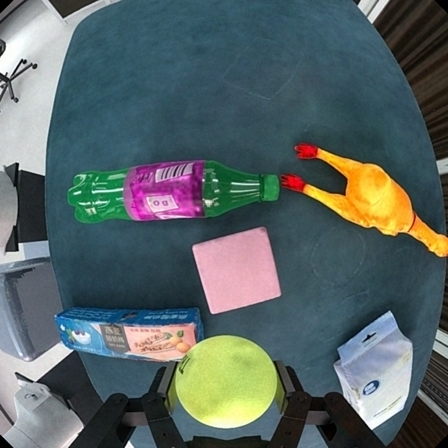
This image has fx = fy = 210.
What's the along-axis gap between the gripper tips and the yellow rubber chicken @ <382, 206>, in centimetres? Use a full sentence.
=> Only counting the approach direction, the yellow rubber chicken @ <382, 206> is forward of the fingertip plane by 7cm.
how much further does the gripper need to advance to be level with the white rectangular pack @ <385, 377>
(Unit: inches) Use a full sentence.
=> The along-axis distance from the fingertips to the white rectangular pack @ <385, 377> works out to 2in.
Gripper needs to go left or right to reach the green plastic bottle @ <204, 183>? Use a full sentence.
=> The side of the gripper that the green plastic bottle @ <204, 183> is on is the left.
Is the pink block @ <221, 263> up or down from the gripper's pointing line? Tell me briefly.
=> It's up.
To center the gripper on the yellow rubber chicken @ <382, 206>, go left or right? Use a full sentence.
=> Relative to the gripper, the yellow rubber chicken @ <382, 206> is on the right.
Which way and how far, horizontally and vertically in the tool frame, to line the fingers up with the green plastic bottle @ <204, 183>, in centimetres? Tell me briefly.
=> The gripper should go 2cm left and 14cm up.
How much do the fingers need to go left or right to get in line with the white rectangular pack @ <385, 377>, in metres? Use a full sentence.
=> In the left-right direction, the white rectangular pack @ <385, 377> is displaced from the claw by 0.22m right.
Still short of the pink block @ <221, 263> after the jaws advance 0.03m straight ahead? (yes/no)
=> yes
